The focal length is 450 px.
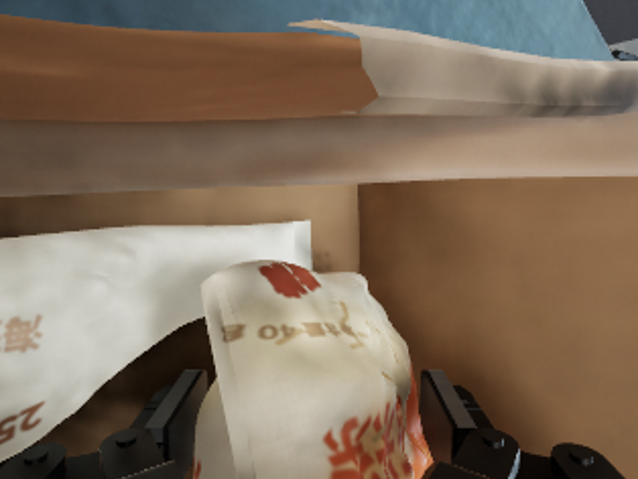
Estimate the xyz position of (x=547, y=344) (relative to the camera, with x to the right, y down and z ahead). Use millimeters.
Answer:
(72, 32, 142)

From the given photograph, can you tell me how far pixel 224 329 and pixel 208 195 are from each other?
0.066m

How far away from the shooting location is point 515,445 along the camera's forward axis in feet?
0.369

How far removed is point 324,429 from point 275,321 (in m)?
0.030

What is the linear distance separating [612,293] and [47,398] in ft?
0.527

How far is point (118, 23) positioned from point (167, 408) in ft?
0.420

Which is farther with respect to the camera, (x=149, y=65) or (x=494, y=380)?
(x=494, y=380)

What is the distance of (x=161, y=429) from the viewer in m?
0.123

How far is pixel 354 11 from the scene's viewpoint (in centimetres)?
20.9

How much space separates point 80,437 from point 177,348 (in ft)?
0.128

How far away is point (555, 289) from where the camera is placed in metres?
0.139

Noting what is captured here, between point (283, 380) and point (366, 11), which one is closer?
point (283, 380)

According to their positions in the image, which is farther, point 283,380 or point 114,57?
point 283,380

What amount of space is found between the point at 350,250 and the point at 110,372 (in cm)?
11.2

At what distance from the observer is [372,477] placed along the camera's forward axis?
12.3 centimetres

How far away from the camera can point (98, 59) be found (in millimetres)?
19

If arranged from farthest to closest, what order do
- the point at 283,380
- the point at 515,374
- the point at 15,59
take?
1. the point at 515,374
2. the point at 283,380
3. the point at 15,59

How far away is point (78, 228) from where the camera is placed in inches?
5.75

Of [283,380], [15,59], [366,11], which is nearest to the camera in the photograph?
[15,59]

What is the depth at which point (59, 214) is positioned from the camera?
0.468 feet

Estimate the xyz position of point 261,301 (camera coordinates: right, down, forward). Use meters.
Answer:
(-0.016, 0.017, 0.126)

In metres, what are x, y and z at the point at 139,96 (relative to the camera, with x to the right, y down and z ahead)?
(-0.012, -0.009, 0.028)

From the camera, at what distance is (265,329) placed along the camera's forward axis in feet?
0.404
